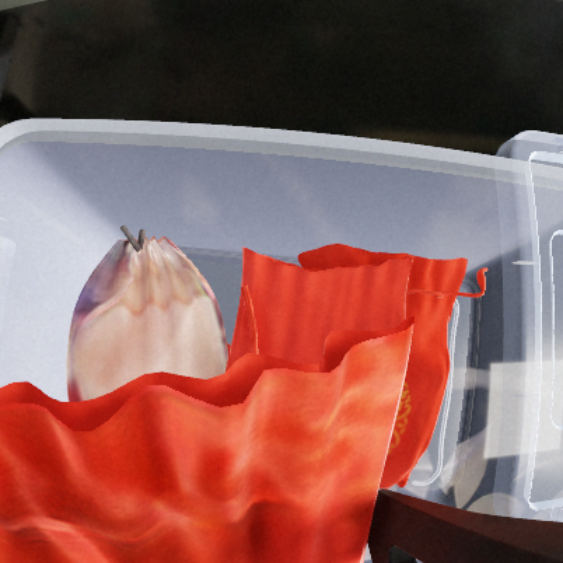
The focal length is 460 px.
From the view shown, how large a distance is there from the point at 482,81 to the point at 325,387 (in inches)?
13.24

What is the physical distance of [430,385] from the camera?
240mm

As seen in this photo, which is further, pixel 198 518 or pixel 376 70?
pixel 376 70

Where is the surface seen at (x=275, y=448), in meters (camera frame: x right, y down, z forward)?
(0.000, 0.027, 0.072)

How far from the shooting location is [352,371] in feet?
0.25

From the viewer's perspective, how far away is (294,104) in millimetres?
306

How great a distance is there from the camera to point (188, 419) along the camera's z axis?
0.06 m

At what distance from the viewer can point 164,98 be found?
0.30m

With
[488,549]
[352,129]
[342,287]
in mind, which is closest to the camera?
[488,549]

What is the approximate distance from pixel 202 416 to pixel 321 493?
1.35 inches

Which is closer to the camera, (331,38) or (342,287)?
(342,287)

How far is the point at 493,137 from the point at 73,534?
34.4 centimetres

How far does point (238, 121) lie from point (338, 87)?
0.251 ft

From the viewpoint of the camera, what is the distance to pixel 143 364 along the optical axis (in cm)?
22.9

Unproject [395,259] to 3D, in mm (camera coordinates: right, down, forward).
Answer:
(55, -10, 220)

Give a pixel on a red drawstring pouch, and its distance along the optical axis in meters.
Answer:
(182, 511), 0.073 meters

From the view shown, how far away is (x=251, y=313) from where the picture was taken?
21.7 cm

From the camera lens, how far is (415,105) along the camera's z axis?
310 millimetres
